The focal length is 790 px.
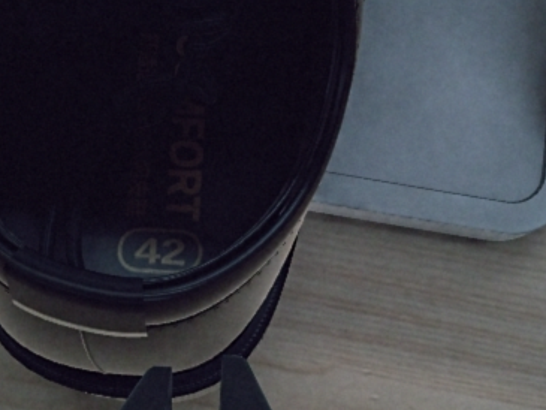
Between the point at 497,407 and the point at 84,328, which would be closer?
the point at 84,328

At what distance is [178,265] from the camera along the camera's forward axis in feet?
0.62

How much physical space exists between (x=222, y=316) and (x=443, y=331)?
114 mm

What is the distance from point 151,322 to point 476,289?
0.464ft

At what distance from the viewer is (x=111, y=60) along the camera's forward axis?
8.00 inches

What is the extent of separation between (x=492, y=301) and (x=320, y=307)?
0.178 feet

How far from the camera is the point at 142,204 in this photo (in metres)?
0.19

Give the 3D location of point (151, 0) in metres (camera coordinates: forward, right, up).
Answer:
(0.209, -0.032, 0.054)

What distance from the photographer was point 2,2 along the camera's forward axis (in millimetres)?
176

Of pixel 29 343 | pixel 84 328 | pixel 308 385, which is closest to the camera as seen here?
pixel 84 328

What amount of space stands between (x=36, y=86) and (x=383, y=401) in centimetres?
13.6

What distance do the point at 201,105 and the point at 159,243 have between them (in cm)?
3.8

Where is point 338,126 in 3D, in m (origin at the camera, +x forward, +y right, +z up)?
(0.157, 0.013, 0.016)

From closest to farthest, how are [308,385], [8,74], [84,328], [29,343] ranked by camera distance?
[84,328]
[29,343]
[8,74]
[308,385]

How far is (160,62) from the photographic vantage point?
205 millimetres

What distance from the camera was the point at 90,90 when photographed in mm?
200

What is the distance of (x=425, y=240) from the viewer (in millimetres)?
251

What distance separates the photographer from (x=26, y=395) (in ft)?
0.76

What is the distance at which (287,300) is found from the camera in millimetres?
244

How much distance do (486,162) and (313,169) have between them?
111mm

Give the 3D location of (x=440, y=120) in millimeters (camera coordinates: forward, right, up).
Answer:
(248, 52, 26)

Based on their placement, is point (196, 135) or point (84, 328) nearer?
point (84, 328)

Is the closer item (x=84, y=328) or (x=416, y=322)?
(x=84, y=328)
